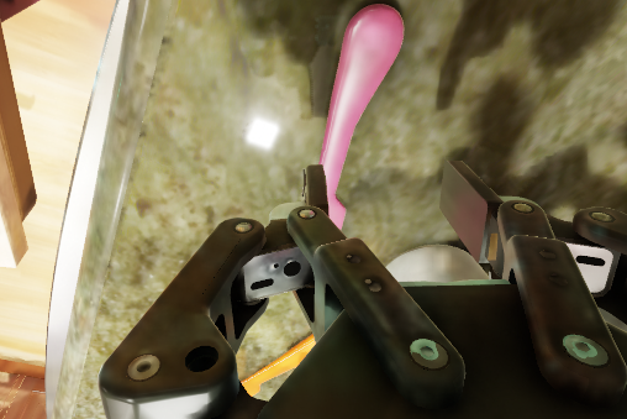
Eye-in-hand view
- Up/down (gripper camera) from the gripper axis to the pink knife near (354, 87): up
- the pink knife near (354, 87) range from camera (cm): 17.2
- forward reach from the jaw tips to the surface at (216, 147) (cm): 3.0
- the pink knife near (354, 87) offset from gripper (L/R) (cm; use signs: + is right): -1.0
